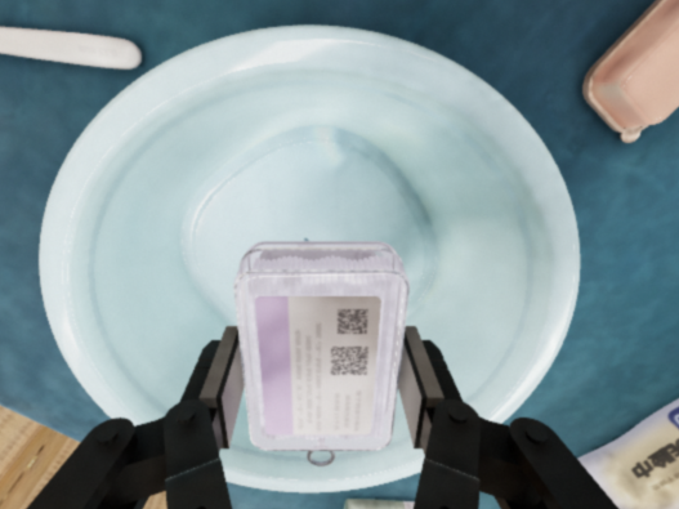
> Which sits further from the lens, the point at <590, 166> or the point at <536, 34>?
the point at <590, 166>
> Please determine how far apart the point at <655, 175> and the point at <116, 474> are.
about 0.318 metres
> What's the depth to the point at <655, 175>?
about 0.246 metres
> What distance is the point at <116, 474> from the camera at?
about 0.088 metres
> Depth of the point at <201, 9> from the viewer?
about 0.189 metres
> Need depth of the point at <210, 143> from the camera.
about 0.187 metres
> Depth reading at the point at <568, 260>?
about 0.176 metres
> how far is it the point at <201, 9> to the point at <536, 34>
about 0.182 metres
